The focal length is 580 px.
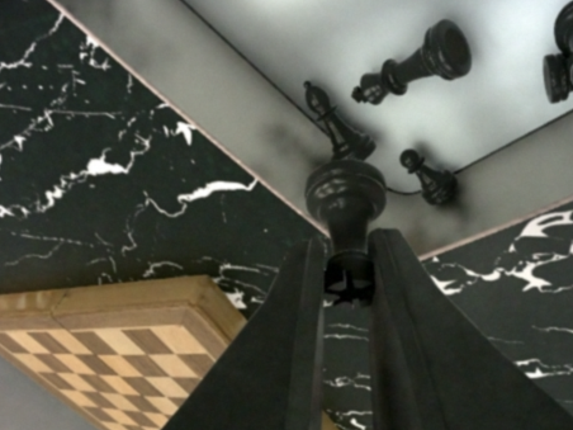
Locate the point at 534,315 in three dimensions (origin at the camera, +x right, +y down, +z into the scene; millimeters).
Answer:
(129, 52, 293)

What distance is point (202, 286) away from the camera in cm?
36.5

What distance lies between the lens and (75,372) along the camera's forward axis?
19.95 inches

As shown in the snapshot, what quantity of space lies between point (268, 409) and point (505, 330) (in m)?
0.271

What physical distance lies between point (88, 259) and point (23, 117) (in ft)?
0.404

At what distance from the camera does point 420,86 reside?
216 mm

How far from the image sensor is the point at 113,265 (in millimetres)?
404

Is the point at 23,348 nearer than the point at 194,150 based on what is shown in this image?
No

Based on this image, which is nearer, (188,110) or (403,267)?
(403,267)

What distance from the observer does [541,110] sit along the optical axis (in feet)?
0.673

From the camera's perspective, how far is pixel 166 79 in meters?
0.207

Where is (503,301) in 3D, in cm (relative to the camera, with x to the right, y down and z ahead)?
(11.3, 4.5, 29.4)

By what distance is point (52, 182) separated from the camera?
1.165 feet

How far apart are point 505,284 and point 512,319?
0.028m

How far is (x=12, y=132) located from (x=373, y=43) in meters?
0.224

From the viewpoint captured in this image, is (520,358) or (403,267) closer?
(403,267)

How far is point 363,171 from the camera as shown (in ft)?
0.386
